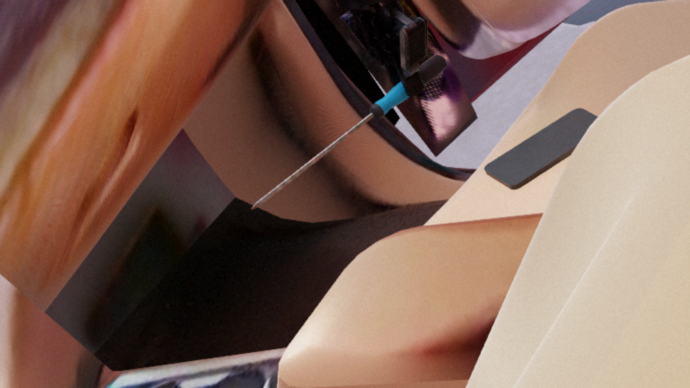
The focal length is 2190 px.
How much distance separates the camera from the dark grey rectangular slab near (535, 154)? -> I'd say 2.19 meters.
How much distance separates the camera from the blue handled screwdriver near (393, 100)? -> I'd say 2.43 meters.
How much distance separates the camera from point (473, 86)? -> I'd say 3.02 meters.
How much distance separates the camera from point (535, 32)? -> I'd say 2.89 meters.
